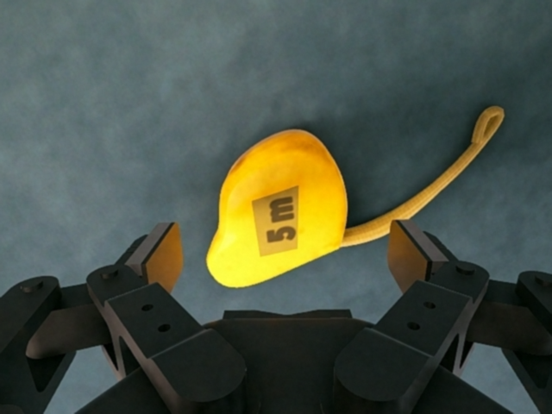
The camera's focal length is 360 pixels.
In this picture, how far from the camera is the point at x=457, y=379 (centimeters)? Just the number.
6.7
Along the viewing direction, how far away is the yellow tape measure at x=288, y=186 (centimeters)? Just the number.
18.4
Which one is farther, camera-wise: the point at x=40, y=342 or the point at x=258, y=375?
point at x=40, y=342
Work out how far the point at x=457, y=379 is from the yellow tape measure at x=288, y=186. Measure in centimeters. Just the number.
12.7
Depth reading at the point at x=495, y=166 (centimeters)? Just the number.
21.5
Estimate the camera's range to the point at x=67, y=229. Measure in centimeters. Just the number.
23.0
Who is nearer to the camera, the point at x=474, y=409 or the point at x=458, y=268?
point at x=474, y=409
